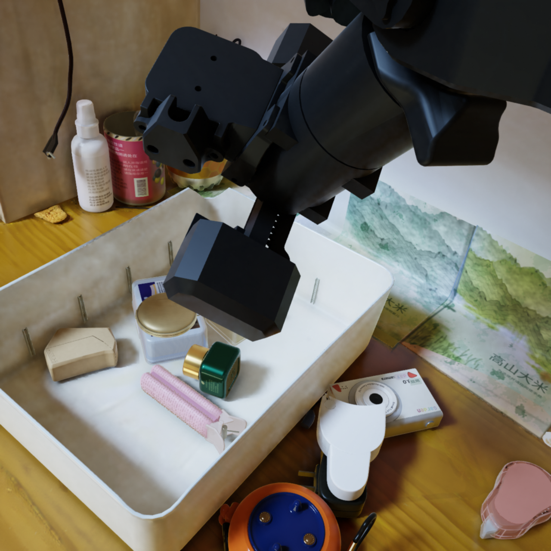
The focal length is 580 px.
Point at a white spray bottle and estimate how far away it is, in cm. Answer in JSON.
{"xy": [97, 188], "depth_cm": 71.3}
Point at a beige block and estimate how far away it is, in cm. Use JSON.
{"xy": [63, 359], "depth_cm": 52.1}
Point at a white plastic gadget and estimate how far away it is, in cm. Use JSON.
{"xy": [342, 441], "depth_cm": 46.1}
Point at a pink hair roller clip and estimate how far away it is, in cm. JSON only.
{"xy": [196, 407], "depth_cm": 49.8}
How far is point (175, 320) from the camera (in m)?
0.54
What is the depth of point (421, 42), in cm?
16.7
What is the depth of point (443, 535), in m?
0.46
